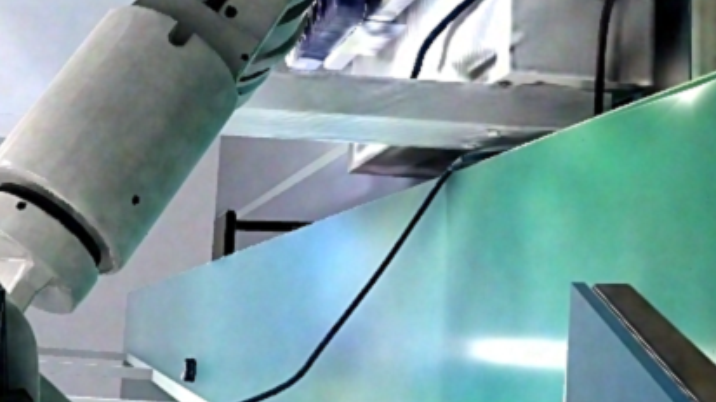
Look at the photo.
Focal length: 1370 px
(1) Guess how far the point at (628, 126) is from the lens.
Solution: 78.3 cm.
(2) What depth would a depth sensor at the camera report for the point at (572, 293)?
Solution: 20.2 cm.
(3) Camera distance of the point at (73, 75)?
Solution: 56.1 cm.
(4) In this picture, how far from the camera is the point at (82, 26)?
Solution: 95.7 cm.
(5) Give me the depth of the point at (433, 35).
Solution: 98.3 cm.
